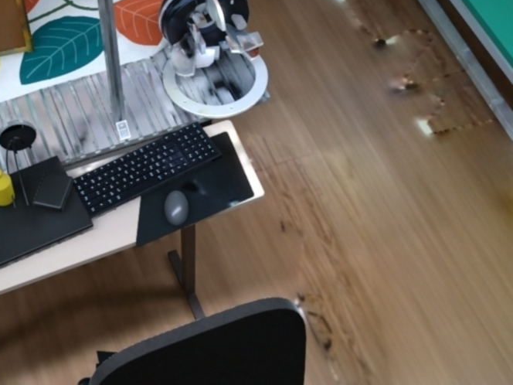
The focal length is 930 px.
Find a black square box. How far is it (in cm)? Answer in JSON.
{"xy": [59, 189], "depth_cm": 232.2}
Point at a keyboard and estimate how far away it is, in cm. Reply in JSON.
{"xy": [136, 168], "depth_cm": 240.4}
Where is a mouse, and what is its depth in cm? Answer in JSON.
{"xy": [177, 199], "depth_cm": 233.1}
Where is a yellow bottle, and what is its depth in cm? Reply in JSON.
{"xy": [3, 195], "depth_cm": 227.7}
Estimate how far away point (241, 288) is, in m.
3.036
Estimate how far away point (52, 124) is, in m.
2.482
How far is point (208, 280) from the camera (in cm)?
305.1
